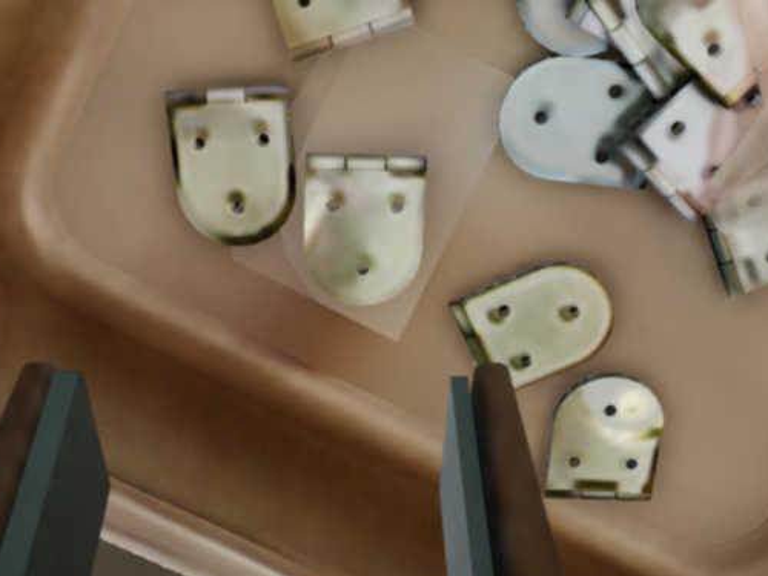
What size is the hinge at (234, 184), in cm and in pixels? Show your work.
Real size: about 4.3 cm
Opposite edges: (226, 87), (240, 245)
Apparent size = sqrt((240 - 226)^2 + (245 - 87)^2) = 159 px
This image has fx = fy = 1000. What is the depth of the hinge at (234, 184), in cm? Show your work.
Depth = focal length * real size / apparent size = 1000 * 4.3 / 159 = 27.0 cm
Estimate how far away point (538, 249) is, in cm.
28.3
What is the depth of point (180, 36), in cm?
26.2
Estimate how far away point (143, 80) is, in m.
0.266
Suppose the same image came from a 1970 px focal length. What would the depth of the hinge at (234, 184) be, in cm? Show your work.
Depth = focal length * real size / apparent size = 1970 * 4.3 / 159 = 53.3 cm
